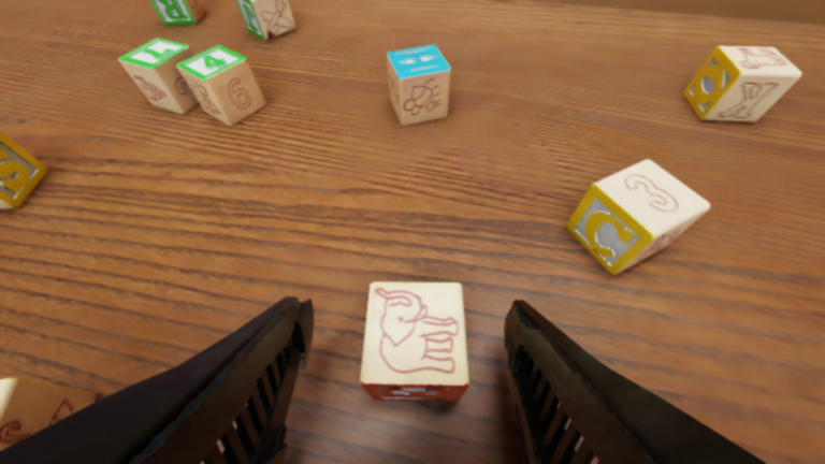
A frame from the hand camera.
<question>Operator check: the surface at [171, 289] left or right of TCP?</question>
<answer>left</answer>
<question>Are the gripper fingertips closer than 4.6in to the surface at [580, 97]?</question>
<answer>no</answer>
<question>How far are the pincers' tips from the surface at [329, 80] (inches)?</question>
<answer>roughly 7.6in</answer>
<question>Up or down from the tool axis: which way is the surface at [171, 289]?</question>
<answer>down</answer>
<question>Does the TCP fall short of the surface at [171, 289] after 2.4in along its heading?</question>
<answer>no</answer>
